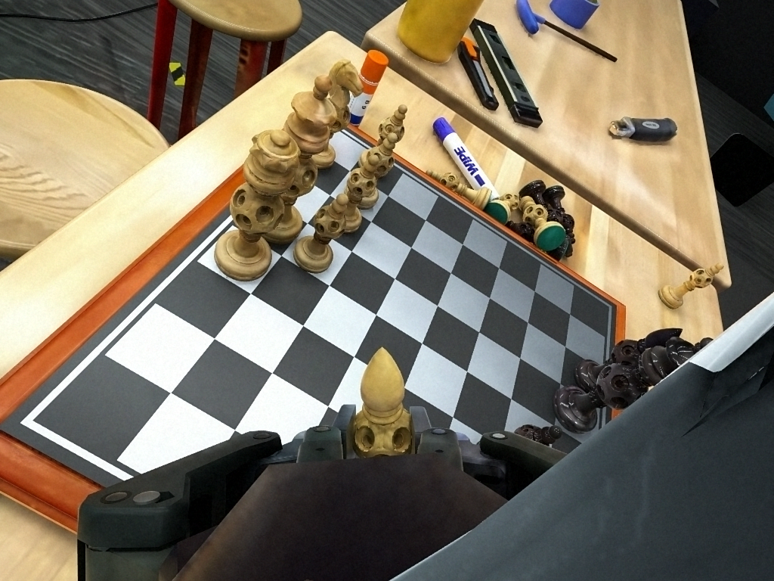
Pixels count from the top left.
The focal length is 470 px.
Q1. How long is a straight line from the fingertips to the white marker seen at 463,160?
A1. 37.3 cm

